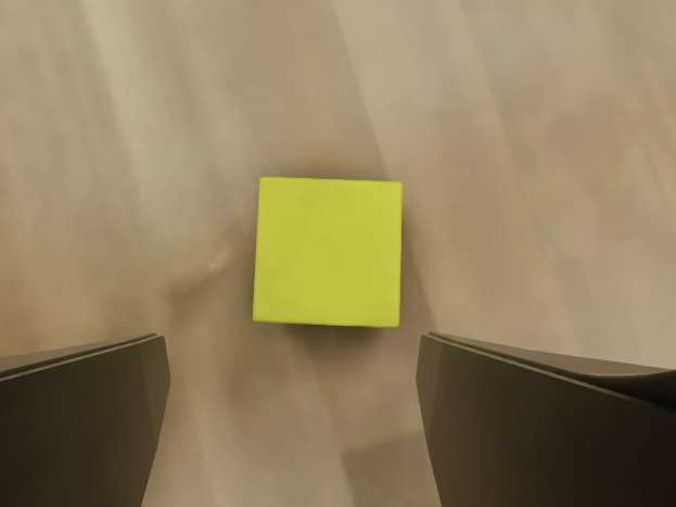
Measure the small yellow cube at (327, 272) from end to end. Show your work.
Physical span ~ 2.5 cm
Edge pixels: (325, 324), (331, 179)
Span in the image = sqrt((331 - 325)**2 + (324 - 179)**2) = 145 px
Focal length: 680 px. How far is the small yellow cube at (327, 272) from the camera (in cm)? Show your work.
Depth = focal length * physical span / span in the image = 680 * 2.5 / 145 = 11.7 cm
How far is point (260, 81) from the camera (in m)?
0.151
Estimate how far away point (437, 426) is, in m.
0.103
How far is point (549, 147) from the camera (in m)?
0.148
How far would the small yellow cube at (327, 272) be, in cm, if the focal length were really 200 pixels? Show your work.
Depth = focal length * physical span / span in the image = 200 * 2.5 / 145 = 3.4 cm
